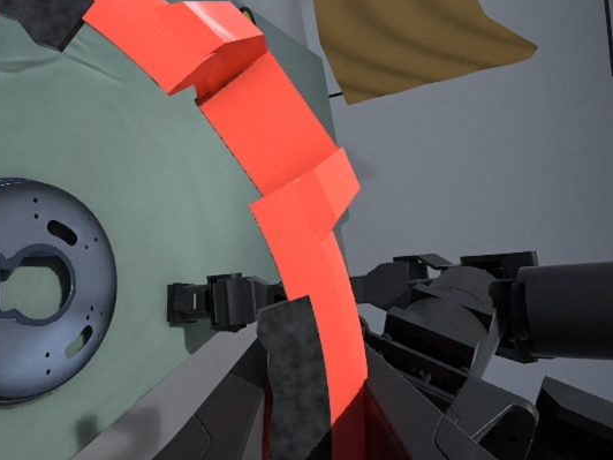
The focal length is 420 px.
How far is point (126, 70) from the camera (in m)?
0.676
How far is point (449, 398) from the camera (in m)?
0.212
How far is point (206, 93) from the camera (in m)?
0.101
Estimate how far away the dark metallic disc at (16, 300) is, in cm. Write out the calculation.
Physical size ≈ 22.6 cm
Endpoints: (16, 177), (16, 404)
Size in pixels = 404 - 177 = 227 px
Depth = focal length · physical size / size in pixels = 420 · 22.6 / 227 = 41.8 cm
